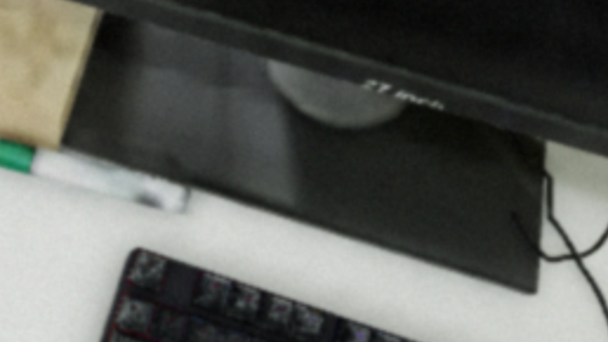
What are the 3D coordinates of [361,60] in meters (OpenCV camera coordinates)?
(0.024, -0.051, 0.324)

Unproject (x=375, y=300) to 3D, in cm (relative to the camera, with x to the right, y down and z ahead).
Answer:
(4.1, 7.9, 45.4)

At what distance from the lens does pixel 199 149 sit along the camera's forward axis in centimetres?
43.1

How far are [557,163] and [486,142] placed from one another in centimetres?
6.1

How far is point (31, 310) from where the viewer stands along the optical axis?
37.7cm

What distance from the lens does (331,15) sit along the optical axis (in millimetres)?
297

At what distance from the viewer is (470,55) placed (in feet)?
1.030

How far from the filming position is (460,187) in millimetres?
488

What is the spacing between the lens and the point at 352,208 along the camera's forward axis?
45.6 cm

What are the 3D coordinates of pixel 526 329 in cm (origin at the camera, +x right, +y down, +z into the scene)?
(13.5, 9.8, 48.5)

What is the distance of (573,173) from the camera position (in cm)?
53.6

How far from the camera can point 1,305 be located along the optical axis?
0.372 metres

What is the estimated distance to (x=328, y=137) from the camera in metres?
0.465
